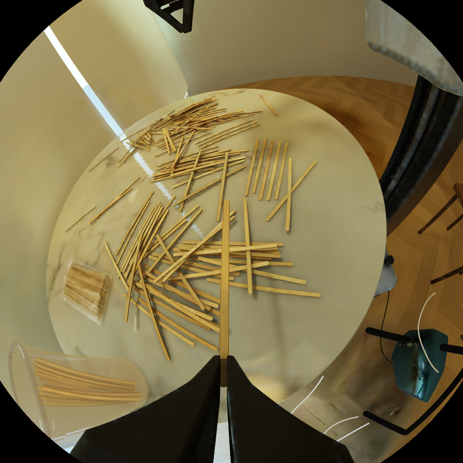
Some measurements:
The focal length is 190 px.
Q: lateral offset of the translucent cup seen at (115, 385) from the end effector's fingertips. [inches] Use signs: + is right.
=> -4.7
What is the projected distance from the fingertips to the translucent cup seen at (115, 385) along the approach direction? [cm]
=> 4.4
